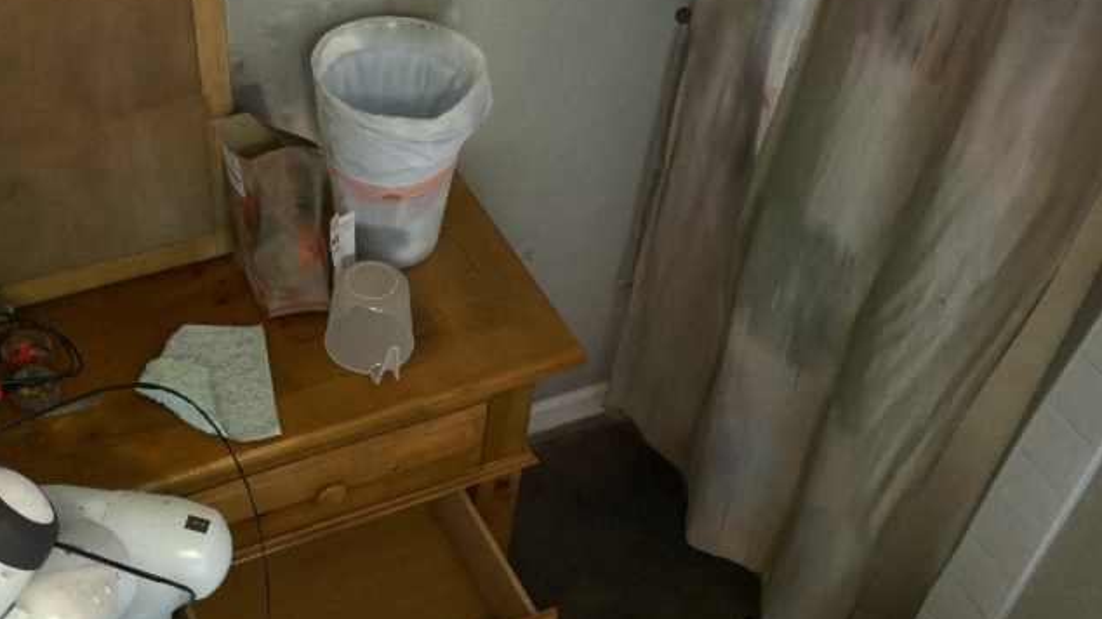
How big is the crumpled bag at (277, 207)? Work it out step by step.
Physical span ≈ 28.1 cm
Opposite edges: (263, 123), (296, 312)
Span in pixels = √((296 − 263)² + (312 − 123)²) = 192 px
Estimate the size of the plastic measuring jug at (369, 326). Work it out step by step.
Physical span ≈ 16.1 cm
Opposite edges: (369, 261), (369, 373)
Span in pixels = 373 − 261 = 112 px
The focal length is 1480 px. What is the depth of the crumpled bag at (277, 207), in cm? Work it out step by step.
Distance from the camera = focal length × physical span / span in pixels = 1480 × 28.1 / 192 = 216.6 cm
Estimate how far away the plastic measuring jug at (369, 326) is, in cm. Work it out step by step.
Distance from the camera = focal length × physical span / span in pixels = 1480 × 16.1 / 112 = 212.8 cm
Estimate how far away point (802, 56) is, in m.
2.265
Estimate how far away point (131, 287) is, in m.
2.224
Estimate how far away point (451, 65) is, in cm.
217.7
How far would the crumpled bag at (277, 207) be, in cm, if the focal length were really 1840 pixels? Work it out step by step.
Distance from the camera = focal length × physical span / span in pixels = 1840 × 28.1 / 192 = 269.3 cm
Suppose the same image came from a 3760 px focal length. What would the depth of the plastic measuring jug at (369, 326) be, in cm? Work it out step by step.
Distance from the camera = focal length × physical span / span in pixels = 3760 × 16.1 / 112 = 540.5 cm
